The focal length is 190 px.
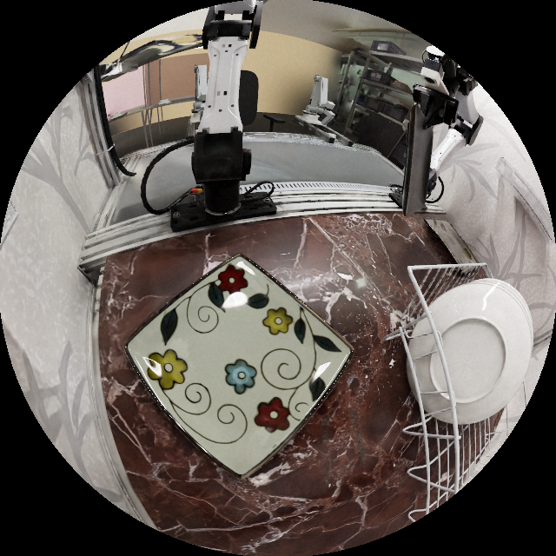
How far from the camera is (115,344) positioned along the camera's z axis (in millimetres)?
185

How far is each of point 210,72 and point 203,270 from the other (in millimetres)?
307

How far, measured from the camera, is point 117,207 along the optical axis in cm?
32.7

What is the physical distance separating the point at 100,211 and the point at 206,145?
35.0 cm

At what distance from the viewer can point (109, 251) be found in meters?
0.256

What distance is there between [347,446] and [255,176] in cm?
56.6

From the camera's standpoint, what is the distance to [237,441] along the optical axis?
0.149 metres

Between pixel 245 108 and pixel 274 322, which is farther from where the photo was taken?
pixel 245 108

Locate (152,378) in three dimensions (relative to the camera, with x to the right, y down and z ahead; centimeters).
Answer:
(-14.1, 11.3, 16.4)

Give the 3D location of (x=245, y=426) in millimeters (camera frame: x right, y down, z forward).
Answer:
(-35, 158, 162)

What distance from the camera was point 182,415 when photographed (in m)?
0.149

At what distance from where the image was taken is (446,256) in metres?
0.411

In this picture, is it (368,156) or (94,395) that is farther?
(368,156)

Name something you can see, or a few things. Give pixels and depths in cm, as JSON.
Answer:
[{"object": "white wire dish rack", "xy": [428, 313], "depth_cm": 14.8}, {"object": "black tray", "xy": [416, 176], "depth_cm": 28.0}]

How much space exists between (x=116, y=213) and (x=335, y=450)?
23.40 inches

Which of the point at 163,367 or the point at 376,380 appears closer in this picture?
the point at 163,367

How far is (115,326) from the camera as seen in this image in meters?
0.197

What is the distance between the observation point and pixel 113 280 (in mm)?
231
